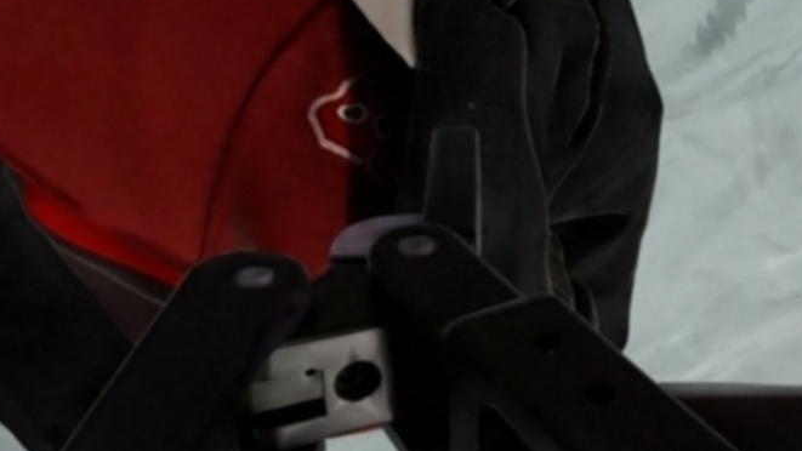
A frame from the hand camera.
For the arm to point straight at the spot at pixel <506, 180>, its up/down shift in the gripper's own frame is 0.046 m down.
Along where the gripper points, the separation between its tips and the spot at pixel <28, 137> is 0.113 m.
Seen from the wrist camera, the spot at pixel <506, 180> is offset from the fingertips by 0.028 m left.
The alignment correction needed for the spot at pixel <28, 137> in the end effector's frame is 0.164 m left and 0.039 m down.
